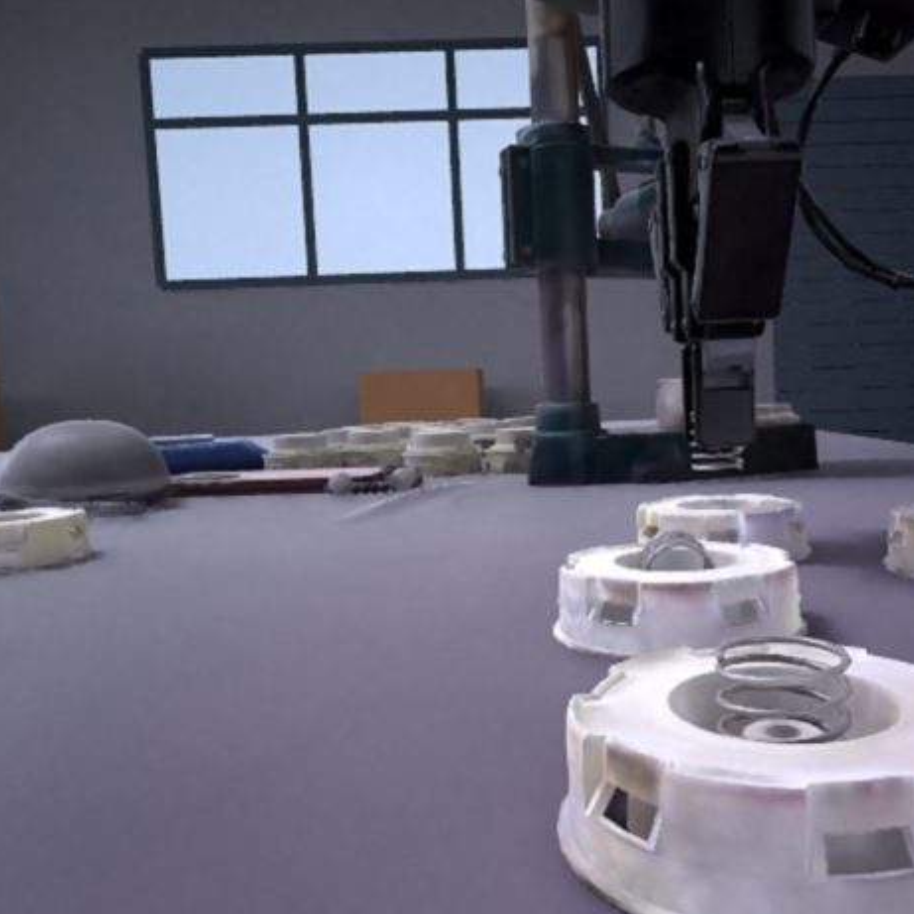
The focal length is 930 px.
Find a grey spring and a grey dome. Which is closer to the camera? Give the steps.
Grey spring: pixel (817, 643), depth ~ 13.7 cm
Grey dome: pixel (117, 482), depth ~ 55.5 cm
Depths: 13.7 < 55.5
Closer: grey spring
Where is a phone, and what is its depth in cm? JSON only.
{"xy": [187, 484], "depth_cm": 63.6}
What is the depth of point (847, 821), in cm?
10.5
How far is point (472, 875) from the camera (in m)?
0.124
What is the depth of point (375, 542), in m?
0.410
